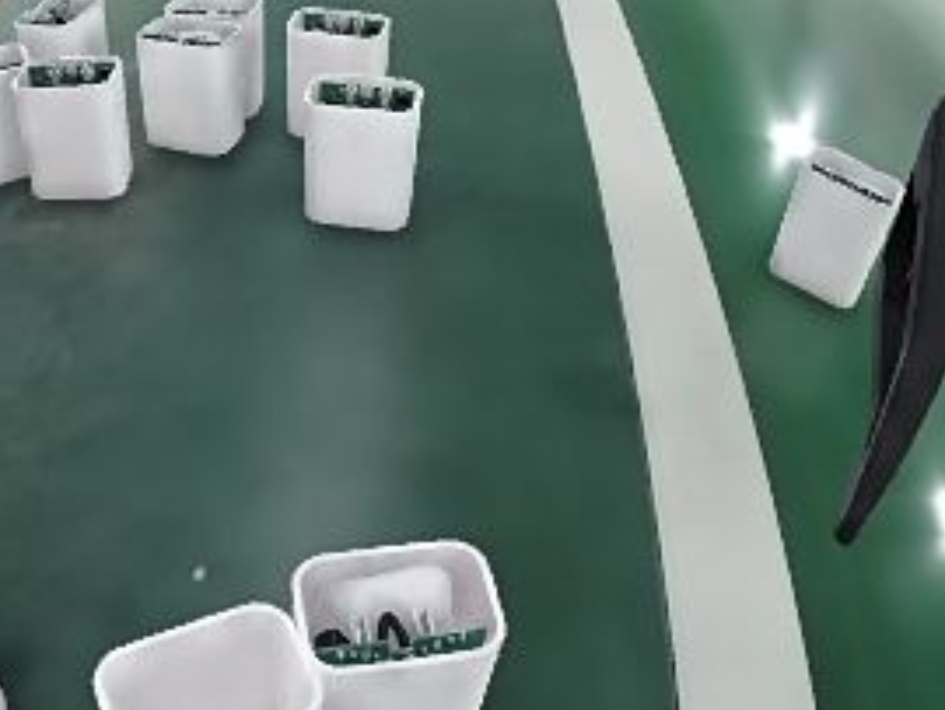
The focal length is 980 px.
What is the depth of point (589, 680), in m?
0.253
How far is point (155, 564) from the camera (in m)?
0.272
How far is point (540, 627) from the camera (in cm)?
26.3
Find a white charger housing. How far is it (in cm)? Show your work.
Location: (421, 708)
Edges: (315, 668), (500, 641)
Apparent size = sqrt((500 - 315)^2 + (668 - 641)^2) = 187 px
Real size ≈ 3.8 cm
Distance from the camera = focal length * real size / apparent size = 980 * 3.8 / 187 = 19.9 cm
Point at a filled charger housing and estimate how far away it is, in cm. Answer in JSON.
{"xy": [204, 117], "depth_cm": 39.7}
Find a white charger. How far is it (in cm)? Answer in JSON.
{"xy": [827, 204], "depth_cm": 34.7}
